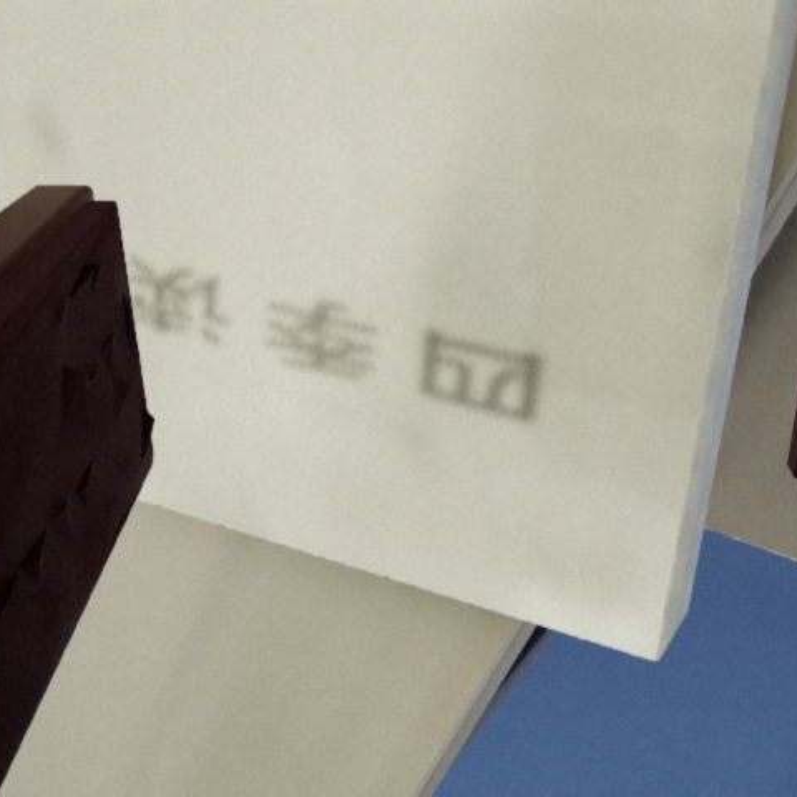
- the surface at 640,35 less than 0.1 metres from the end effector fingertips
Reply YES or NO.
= YES.
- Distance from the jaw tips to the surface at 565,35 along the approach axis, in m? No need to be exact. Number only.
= 0.07
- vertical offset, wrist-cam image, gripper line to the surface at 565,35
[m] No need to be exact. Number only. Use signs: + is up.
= 0.01
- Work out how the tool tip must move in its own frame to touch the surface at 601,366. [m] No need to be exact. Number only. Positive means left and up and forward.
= [-0.02, -0.03, 0.06]
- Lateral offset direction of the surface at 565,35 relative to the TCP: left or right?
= right
